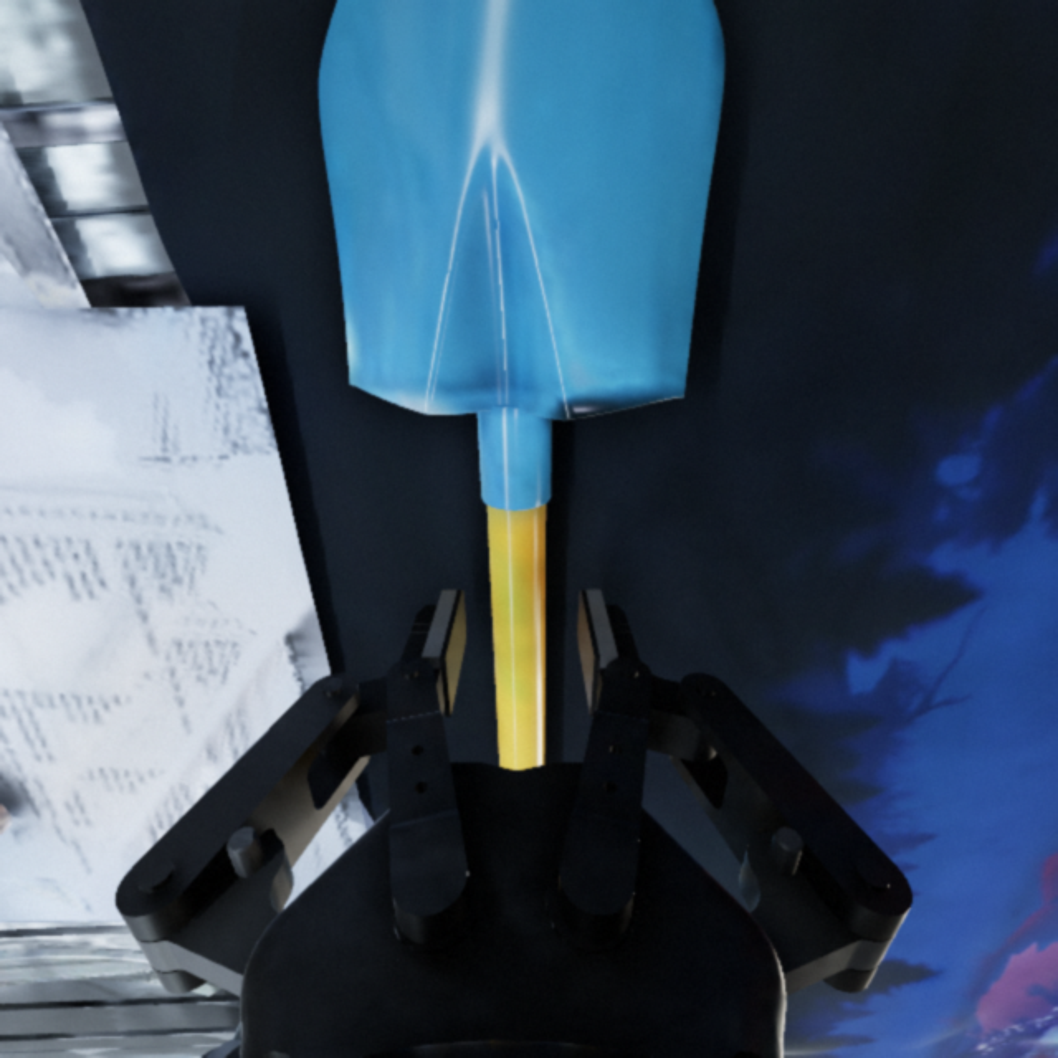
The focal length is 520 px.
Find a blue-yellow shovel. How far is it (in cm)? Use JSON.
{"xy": [496, 235], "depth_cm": 12.5}
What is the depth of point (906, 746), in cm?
23.4
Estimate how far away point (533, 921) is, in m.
0.084
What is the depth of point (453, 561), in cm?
19.1
